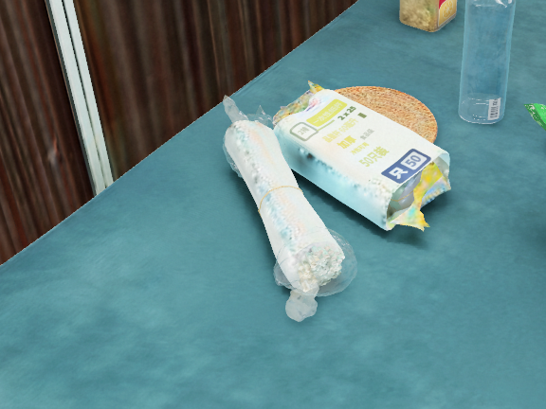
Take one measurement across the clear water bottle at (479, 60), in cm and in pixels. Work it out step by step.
Real size ≈ 4.8 cm
Endpoints: (462, 59), (508, 62)
Apparent size = √((508 - 462)² + (62 - 59)²) = 46 px
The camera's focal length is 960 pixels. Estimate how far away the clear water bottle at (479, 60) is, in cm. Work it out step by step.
Depth = focal length × real size / apparent size = 960 × 4.8 / 46 = 100.2 cm
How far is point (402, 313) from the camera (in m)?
0.846
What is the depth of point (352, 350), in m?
0.819
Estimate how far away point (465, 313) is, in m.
0.840
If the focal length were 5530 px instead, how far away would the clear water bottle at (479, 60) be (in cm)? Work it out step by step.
Depth = focal length × real size / apparent size = 5530 × 4.8 / 46 = 577.0 cm
